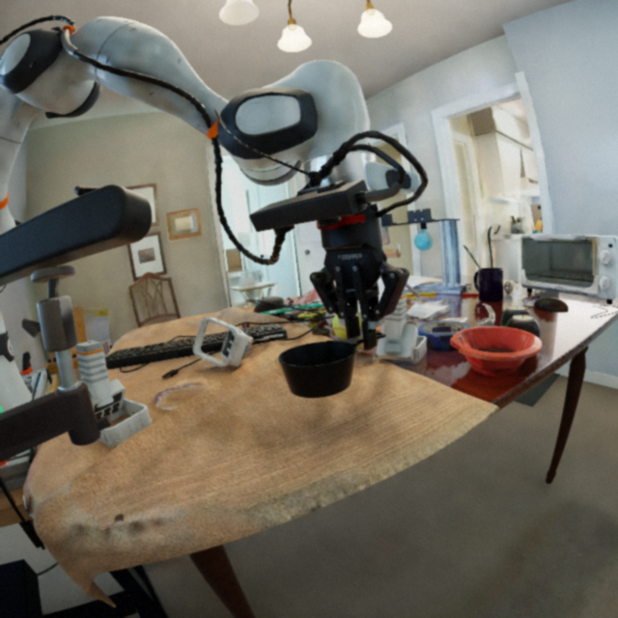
Between the black keyboard at x=179, y=349 and the red bowl at x=491, y=341, the one closer to the camera is the red bowl.
Seen from the camera, the surface at x=194, y=374 lies at a depth of fifty-five centimetres.
Between the toaster oven at x=549, y=268 and the small black pan at x=333, y=370, the greater distance from the camera belongs to the toaster oven.
The depth of the surface at x=140, y=459 is twenty-nine centimetres.
The distance from the toaster oven at x=549, y=268 to the red bowl at x=491, y=341 is sixty centimetres.
